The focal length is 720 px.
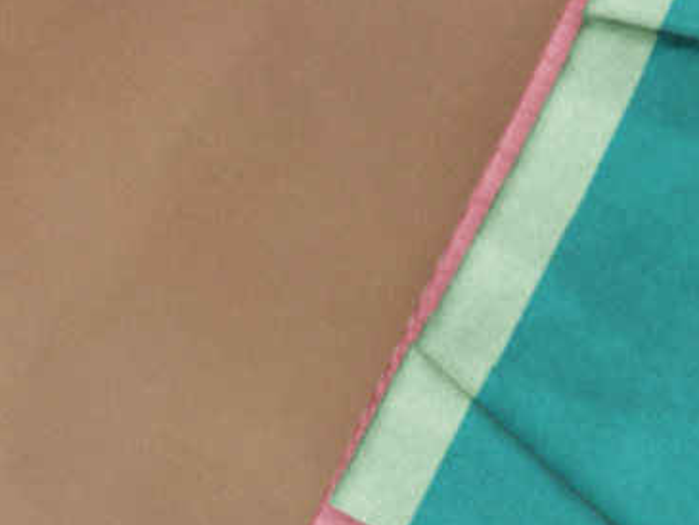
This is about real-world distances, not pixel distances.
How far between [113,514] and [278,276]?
5.43 inches

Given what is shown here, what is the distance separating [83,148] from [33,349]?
10.3cm

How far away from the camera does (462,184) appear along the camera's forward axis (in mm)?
367

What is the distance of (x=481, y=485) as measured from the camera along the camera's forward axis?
0.807 ft

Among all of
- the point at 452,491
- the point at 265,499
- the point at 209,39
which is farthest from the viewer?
the point at 209,39

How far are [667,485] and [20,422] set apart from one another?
0.288m

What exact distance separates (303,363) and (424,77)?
0.158 m

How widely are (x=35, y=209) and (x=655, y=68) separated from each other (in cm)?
29.0

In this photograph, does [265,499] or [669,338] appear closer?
[669,338]

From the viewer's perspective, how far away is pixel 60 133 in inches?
14.41

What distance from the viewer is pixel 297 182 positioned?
36.7 centimetres

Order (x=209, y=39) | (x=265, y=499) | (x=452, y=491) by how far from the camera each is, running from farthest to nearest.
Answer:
1. (x=209, y=39)
2. (x=265, y=499)
3. (x=452, y=491)

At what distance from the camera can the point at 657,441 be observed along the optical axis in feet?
0.827

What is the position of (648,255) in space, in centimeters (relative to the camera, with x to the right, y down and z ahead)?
(10.7, -0.2, 25.9)

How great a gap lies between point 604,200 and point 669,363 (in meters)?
0.062

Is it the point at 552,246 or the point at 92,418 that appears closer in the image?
the point at 552,246

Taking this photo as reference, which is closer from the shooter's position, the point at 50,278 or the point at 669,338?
the point at 669,338

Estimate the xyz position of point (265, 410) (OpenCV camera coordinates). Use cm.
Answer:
(-4.1, 7.2, 35.5)

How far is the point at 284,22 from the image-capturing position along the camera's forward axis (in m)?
0.375

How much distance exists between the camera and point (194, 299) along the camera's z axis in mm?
360

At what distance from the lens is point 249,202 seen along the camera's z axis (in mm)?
365

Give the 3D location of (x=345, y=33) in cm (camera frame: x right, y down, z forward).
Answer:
(-0.2, -11.9, 37.5)

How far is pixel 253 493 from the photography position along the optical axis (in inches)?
13.80
